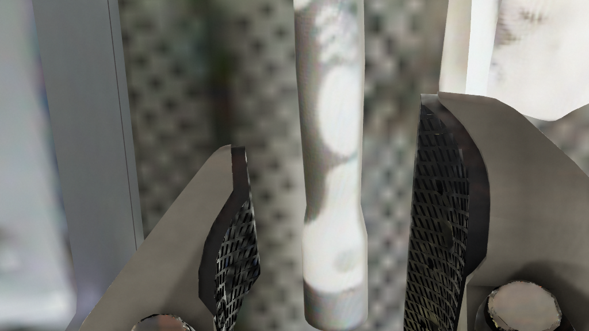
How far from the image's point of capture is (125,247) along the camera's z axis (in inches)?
5.89

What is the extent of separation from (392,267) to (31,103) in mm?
90

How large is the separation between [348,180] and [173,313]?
0.058 meters

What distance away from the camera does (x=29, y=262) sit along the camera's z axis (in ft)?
0.435

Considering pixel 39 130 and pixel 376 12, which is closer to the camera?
pixel 39 130

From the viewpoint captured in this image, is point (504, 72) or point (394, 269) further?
point (394, 269)

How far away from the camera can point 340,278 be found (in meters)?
0.149

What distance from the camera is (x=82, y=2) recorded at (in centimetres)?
12.6

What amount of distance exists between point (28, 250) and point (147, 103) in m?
0.042

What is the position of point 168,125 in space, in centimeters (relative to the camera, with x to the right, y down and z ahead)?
(-2.9, -0.9, 15.5)

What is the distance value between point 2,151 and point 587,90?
0.368 feet

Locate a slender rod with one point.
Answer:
[341, 287]

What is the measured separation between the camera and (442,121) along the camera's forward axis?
9.2 centimetres

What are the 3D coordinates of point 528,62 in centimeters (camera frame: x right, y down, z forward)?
(4.6, -2.0, 13.5)

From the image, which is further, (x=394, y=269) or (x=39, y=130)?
(x=394, y=269)

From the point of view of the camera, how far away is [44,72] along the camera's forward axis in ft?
0.391

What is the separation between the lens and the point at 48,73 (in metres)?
0.120

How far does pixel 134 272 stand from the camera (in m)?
0.101
